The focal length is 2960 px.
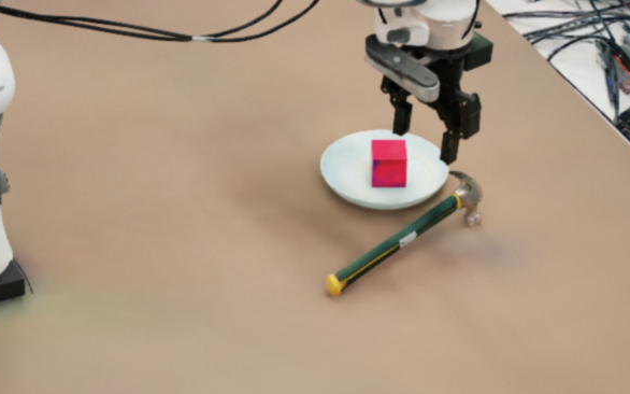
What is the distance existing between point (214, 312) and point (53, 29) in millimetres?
751

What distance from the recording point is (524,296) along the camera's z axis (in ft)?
13.181

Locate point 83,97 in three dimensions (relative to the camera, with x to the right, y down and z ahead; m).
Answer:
(-0.343, -0.147, 4.390)

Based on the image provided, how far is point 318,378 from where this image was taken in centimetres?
386.4

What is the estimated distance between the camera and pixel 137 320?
155.73 inches

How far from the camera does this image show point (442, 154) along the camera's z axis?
3993mm

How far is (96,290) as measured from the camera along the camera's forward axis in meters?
4.008

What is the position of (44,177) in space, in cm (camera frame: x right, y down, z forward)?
(-38.5, -2.8, 422.1)

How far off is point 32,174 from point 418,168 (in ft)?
1.811

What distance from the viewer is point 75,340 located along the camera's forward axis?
12.850 ft

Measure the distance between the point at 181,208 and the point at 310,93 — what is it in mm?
351

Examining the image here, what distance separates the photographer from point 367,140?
14.086 feet

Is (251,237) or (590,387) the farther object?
(251,237)

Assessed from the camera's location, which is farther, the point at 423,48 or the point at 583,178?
the point at 583,178

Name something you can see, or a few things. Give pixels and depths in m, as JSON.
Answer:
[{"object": "hammer", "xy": [467, 192], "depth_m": 4.099}, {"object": "red cube", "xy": [386, 176], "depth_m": 4.201}]

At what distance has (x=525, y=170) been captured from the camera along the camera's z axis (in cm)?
426.2

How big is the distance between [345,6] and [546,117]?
420mm

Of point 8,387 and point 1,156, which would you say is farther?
point 1,156
